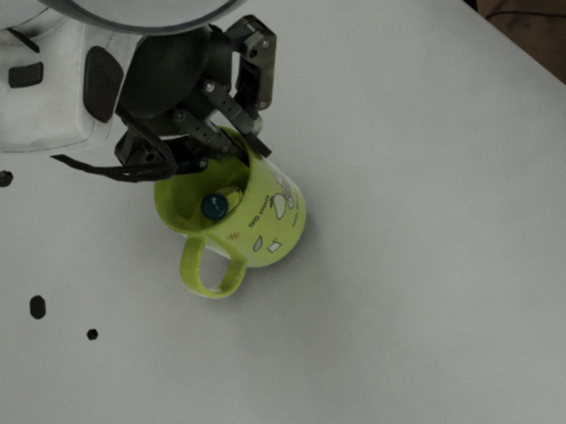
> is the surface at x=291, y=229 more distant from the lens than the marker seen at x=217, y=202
yep
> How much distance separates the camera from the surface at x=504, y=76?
54.7 cm
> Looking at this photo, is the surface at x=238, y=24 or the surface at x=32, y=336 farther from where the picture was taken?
the surface at x=32, y=336
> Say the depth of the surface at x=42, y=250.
66.7 cm
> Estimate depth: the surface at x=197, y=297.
57.7 cm
